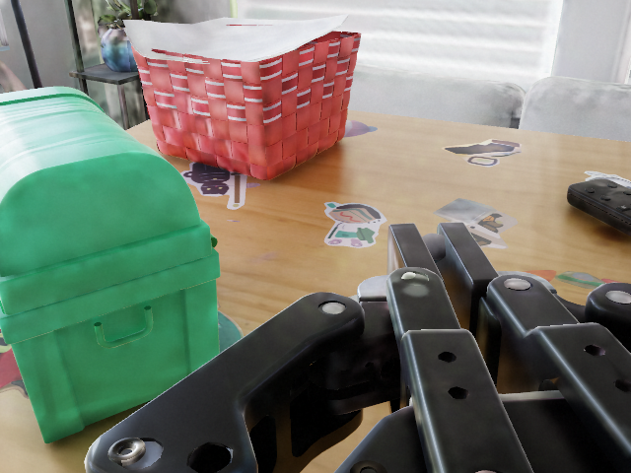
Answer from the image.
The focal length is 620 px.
The red basket at (215,126) has a depth from the camera of 449 millimeters.
By my estimate, the black remote at (609,209) is 375 millimeters from the camera.
The depth of the white paper at (253,46) is 461 millimeters.
The shelf lamp at (106,73) and the black remote at (609,209) are 1852 millimeters apart.
Measured from the camera, the shelf lamp at (106,73) is 1953 millimeters away.
Measured from the camera, the spot at (28,404) is 250 millimeters away.
